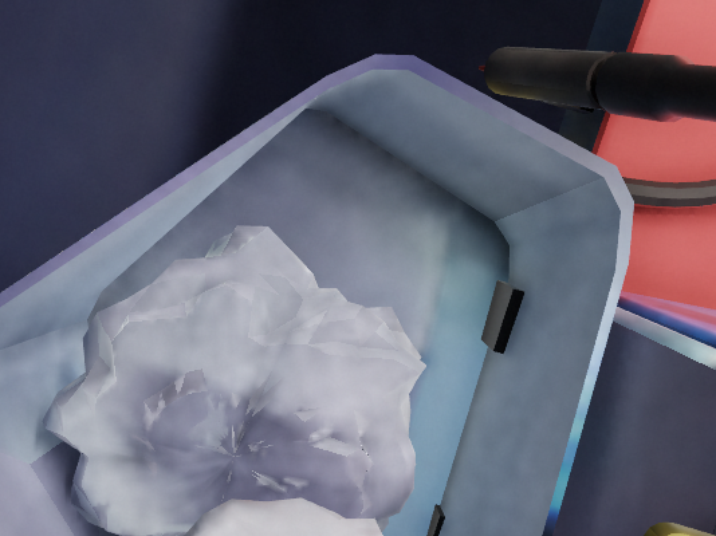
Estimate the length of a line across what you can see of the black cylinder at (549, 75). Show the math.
Actual span ≈ 1.2 cm
Edges: (548, 103), (551, 48)
Span in the image = √((551 − 548)² + (103 − 48)²) = 55 px
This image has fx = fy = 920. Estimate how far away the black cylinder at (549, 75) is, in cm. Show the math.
Depth = focal length × actual span / span in the image = 920 × 1.2 / 55 = 20.1 cm
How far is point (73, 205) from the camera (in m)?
0.94
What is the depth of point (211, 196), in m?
0.24
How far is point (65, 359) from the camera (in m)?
0.22
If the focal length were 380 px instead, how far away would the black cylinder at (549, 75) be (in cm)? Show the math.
Depth = focal length × actual span / span in the image = 380 × 1.2 / 55 = 8.3 cm
